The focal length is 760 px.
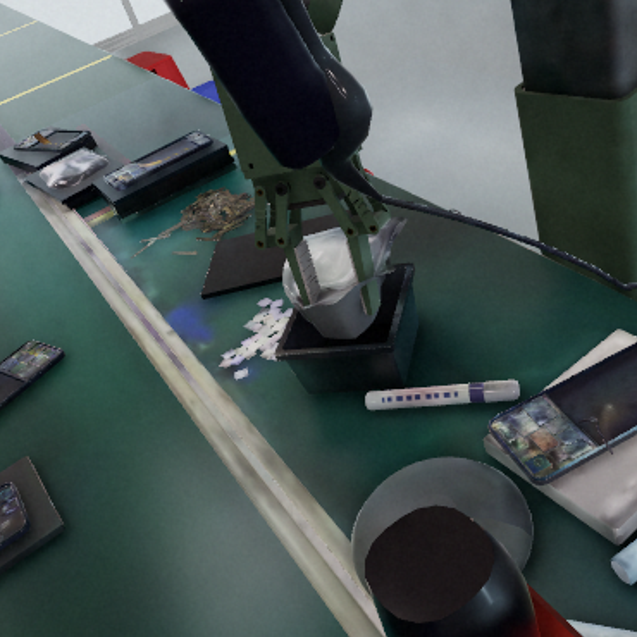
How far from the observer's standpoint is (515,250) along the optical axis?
799 millimetres

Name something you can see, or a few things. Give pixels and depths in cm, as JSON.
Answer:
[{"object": "thick white slab", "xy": [622, 482], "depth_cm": 51.7}, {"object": "opened black smartphone", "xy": [0, 529], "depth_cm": 68.9}]

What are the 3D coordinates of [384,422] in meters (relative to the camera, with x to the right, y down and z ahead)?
(0.058, 0.090, 0.660)

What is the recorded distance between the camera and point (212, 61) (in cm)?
41.6

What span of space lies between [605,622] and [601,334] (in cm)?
27.1

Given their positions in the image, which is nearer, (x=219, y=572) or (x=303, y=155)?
(x=303, y=155)

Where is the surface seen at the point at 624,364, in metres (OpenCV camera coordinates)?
(0.246, 0.037, 0.598)

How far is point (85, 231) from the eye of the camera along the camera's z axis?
1.174m

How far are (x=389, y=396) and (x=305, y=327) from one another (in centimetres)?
12.0

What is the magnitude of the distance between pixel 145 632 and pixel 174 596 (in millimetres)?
31

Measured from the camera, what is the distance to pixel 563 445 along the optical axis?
0.552 m

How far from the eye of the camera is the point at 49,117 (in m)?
1.747

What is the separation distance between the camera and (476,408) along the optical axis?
0.638m

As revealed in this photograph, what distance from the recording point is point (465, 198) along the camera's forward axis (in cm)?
240.9

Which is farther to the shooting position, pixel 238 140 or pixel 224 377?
pixel 224 377

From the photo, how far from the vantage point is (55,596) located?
0.627 meters

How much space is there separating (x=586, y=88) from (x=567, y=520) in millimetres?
472

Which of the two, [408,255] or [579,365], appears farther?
[408,255]
